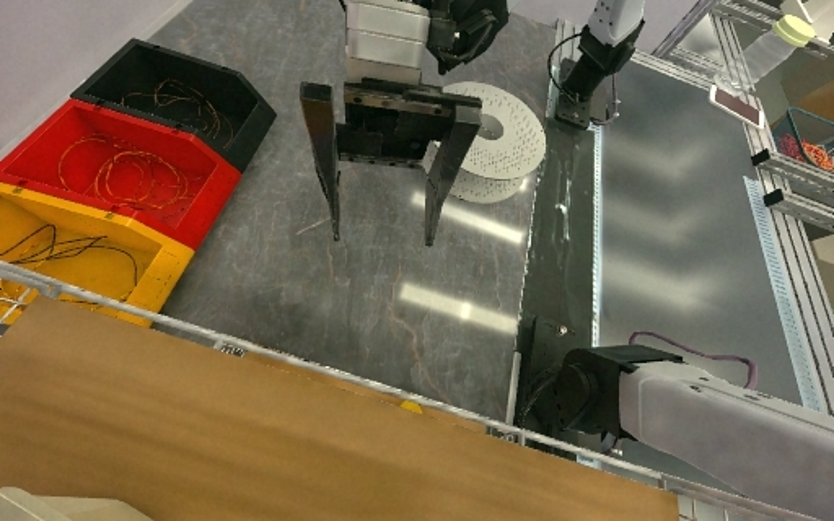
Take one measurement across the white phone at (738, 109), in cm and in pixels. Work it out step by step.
True size ≈ 15.6 cm
Edges: (708, 92), (763, 123)
Apparent size = √((763 − 708)² + (123 − 92)²) = 63 px
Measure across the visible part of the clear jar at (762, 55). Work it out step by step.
True size ≈ 7.7 cm
Edges: (752, 42), (772, 68)
Apparent size = √((772 − 752)² + (68 − 42)²) = 33 px
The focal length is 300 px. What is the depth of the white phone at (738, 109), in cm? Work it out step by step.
Distance = focal length × true size / apparent size = 300 × 15.6 / 63 = 74.3 cm
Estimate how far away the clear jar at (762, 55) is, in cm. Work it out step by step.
Distance = focal length × true size / apparent size = 300 × 7.7 / 33 = 70.0 cm
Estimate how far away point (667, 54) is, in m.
0.793
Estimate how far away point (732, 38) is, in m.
0.940
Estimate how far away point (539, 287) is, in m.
0.455
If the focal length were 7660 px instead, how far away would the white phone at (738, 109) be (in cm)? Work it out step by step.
Distance = focal length × true size / apparent size = 7660 × 15.6 / 63 = 1896.8 cm
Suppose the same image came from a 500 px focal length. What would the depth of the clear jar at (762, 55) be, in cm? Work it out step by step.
Distance = focal length × true size / apparent size = 500 × 7.7 / 33 = 116.7 cm
